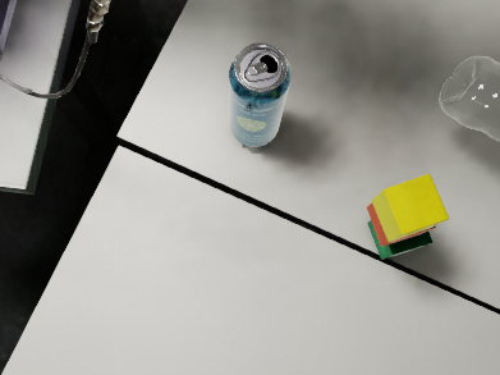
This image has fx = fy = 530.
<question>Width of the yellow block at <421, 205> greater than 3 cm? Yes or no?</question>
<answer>yes</answer>
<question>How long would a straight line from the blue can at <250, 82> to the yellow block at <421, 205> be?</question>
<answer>around 21 cm</answer>
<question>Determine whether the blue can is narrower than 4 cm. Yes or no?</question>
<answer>no</answer>
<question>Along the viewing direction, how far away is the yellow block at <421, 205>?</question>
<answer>around 53 cm</answer>
